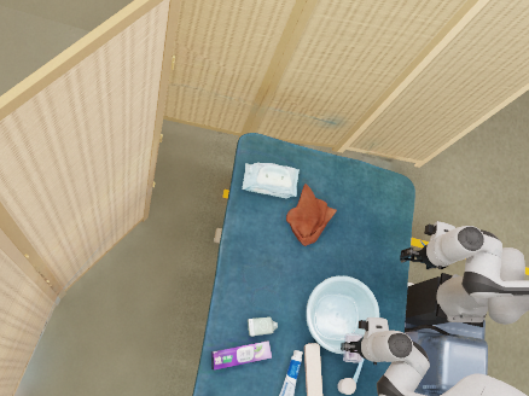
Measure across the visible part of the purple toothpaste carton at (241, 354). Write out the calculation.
Physical span: about 19.0 cm
Endpoints: (211, 361), (270, 349)
Apparent span = sqrt((270 - 211)^2 + (361 - 349)^2) = 60 px
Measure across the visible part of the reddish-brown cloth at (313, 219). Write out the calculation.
Physical span: about 13.0 cm
Endpoints: (294, 207), (324, 227)
Apparent span = sqrt((324 - 294)^2 + (227 - 207)^2) = 36 px
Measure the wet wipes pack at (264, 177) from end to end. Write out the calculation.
Physical span: about 18.5 cm
Endpoints: (245, 174), (296, 184)
Apparent span = sqrt((296 - 245)^2 + (184 - 174)^2) = 52 px
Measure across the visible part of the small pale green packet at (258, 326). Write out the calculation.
Physical span: about 10.5 cm
Endpoints: (247, 326), (277, 326)
Apparent span = 277 - 247 = 30 px
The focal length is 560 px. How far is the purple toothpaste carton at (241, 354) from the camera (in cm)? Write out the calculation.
Depth = focal length * physical span / apparent span = 560 * 19.0 / 60 = 177.3 cm
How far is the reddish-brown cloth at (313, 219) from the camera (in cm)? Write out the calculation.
Depth = focal length * physical span / apparent span = 560 * 13.0 / 36 = 202.2 cm
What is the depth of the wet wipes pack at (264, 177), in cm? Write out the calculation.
Depth = focal length * physical span / apparent span = 560 * 18.5 / 52 = 199.2 cm
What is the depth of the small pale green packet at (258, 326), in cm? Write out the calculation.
Depth = focal length * physical span / apparent span = 560 * 10.5 / 30 = 196.0 cm
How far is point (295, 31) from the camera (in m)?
1.915
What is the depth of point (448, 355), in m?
2.053
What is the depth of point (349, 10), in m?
1.815
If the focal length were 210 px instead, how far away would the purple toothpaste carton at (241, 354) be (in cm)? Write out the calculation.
Depth = focal length * physical span / apparent span = 210 * 19.0 / 60 = 66.5 cm
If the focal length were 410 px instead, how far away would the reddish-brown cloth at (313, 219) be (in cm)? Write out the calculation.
Depth = focal length * physical span / apparent span = 410 * 13.0 / 36 = 148.1 cm
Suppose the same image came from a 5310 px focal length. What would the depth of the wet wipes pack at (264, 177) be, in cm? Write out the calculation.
Depth = focal length * physical span / apparent span = 5310 * 18.5 / 52 = 1889.1 cm
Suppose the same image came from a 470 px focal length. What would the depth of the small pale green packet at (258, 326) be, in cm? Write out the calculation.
Depth = focal length * physical span / apparent span = 470 * 10.5 / 30 = 164.5 cm
